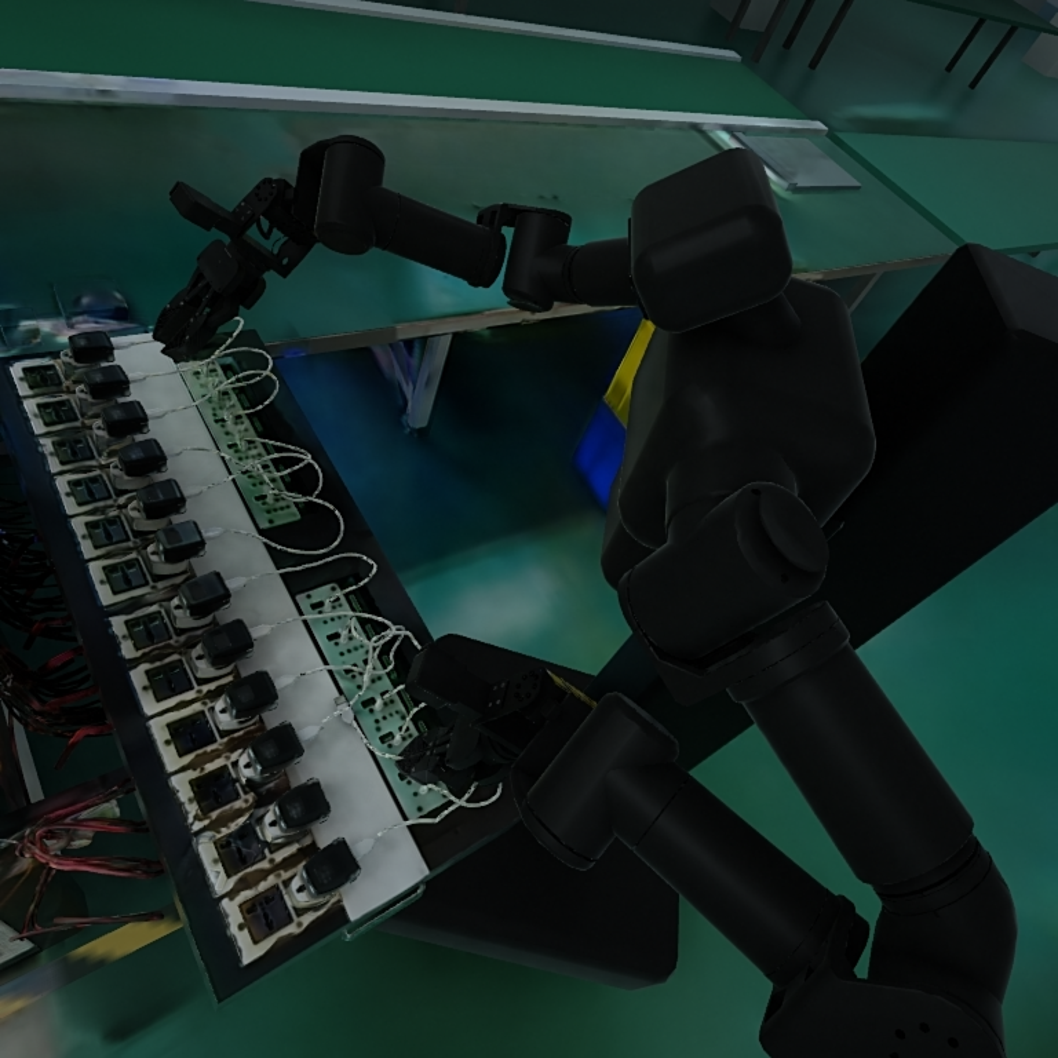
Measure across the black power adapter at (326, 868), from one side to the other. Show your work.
Real size ≈ 4.2 cm
Edge pixels: (317, 852), (339, 889)
Size in pixels = √((339 − 317)² + (889 − 852)²) = 43 px
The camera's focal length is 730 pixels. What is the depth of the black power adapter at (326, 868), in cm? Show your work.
Depth = focal length × real size ÷ size in pixels = 730 × 4.2 ÷ 43 = 71.3 cm
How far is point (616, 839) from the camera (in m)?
1.43
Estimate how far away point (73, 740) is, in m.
0.83
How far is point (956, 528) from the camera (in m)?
0.67
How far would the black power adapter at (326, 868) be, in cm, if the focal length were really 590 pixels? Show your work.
Depth = focal length × real size ÷ size in pixels = 590 × 4.2 ÷ 43 = 57.6 cm
